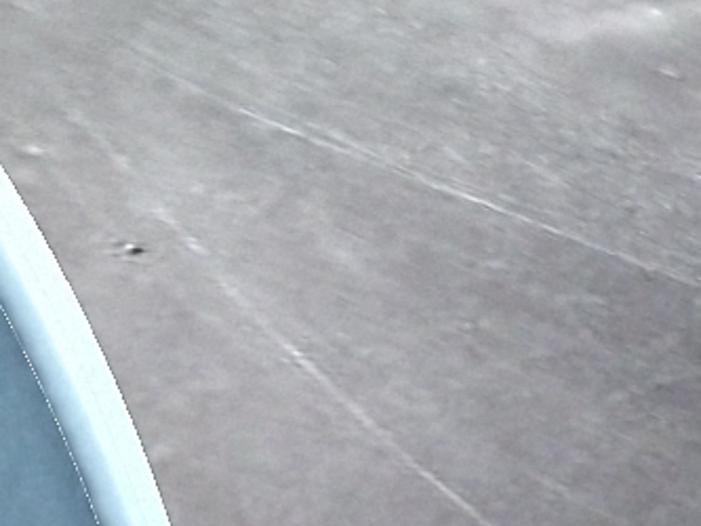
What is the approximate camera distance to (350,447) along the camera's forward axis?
0.49 m

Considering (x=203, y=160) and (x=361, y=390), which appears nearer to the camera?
(x=361, y=390)

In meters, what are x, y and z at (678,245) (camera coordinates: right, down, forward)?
(0.100, -0.005, 0.584)

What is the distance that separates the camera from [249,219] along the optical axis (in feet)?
1.89

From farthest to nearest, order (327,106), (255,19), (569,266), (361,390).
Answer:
1. (255,19)
2. (327,106)
3. (569,266)
4. (361,390)

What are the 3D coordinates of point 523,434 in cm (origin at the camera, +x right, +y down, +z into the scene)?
(4.6, 4.6, 49.9)

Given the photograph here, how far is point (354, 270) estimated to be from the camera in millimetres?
557

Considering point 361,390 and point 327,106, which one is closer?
point 361,390

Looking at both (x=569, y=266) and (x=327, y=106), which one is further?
(x=327, y=106)

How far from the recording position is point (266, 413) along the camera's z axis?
0.50m

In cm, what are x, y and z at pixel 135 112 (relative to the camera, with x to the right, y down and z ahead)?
(-7.2, -5.0, 62.5)

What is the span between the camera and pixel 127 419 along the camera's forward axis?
0.12 meters

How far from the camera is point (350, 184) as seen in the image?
598 millimetres

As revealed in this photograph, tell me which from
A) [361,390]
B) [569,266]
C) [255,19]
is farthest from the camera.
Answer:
[255,19]

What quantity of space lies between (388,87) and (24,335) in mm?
549

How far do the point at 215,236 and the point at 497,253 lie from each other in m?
0.09

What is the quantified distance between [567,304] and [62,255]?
0.15m

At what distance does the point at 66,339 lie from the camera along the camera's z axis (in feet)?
0.36

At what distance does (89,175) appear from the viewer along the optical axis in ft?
1.93

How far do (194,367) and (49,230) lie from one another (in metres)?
0.08

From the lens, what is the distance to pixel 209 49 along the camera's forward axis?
0.67 m

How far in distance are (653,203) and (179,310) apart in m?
0.16

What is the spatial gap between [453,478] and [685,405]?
0.07 meters
